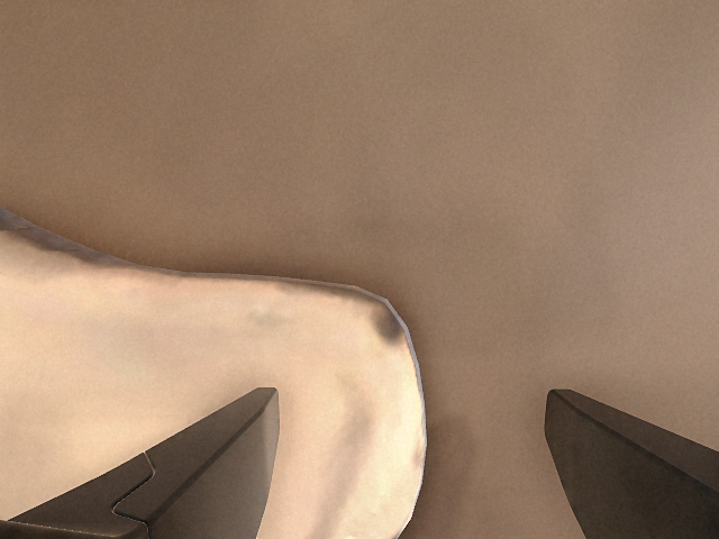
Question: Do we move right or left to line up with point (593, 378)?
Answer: Right

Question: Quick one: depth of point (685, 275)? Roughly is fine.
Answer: Approximately 5 inches

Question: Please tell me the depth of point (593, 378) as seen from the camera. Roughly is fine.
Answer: Approximately 5 inches

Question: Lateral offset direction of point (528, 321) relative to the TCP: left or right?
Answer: Right

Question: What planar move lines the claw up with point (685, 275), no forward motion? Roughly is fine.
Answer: Right: 3 inches / up: 1 inch

